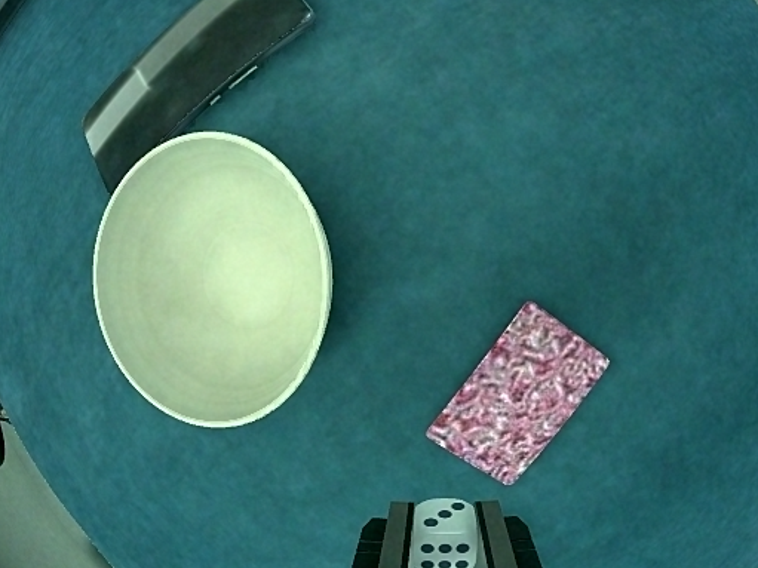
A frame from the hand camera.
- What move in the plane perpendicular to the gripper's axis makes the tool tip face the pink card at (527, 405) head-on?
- 43 mm to the right, 5 mm up
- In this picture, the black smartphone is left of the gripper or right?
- left
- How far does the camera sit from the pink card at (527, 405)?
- 188 mm
